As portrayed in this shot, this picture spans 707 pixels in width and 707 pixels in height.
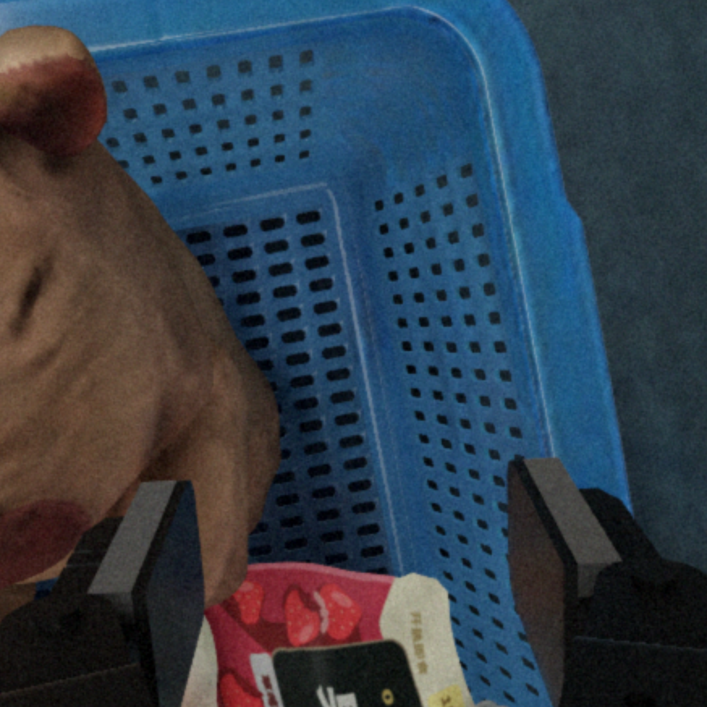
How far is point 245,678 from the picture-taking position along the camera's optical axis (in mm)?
307

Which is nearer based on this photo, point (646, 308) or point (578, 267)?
point (578, 267)

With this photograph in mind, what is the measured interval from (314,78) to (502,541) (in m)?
0.132

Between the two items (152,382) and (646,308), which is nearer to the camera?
(152,382)

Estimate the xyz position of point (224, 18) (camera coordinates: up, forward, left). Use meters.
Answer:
(0.075, 0.246, 0.029)

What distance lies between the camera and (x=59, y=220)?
0.616 ft

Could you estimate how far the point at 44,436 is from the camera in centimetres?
18.5

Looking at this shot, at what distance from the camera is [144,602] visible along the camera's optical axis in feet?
0.392

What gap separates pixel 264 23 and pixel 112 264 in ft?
0.254

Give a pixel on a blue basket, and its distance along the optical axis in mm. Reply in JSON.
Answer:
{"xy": [442, 83], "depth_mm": 268}

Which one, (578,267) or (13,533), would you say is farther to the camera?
(578,267)

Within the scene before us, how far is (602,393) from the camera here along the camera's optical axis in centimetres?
25.9

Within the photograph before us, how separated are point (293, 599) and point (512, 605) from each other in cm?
6.1

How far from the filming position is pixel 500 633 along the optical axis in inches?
12.09

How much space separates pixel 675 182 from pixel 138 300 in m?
0.225

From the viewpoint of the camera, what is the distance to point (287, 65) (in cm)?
26.7

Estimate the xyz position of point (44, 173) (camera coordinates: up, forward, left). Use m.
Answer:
(0.031, 0.189, 0.054)

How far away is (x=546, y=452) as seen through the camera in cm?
25.8
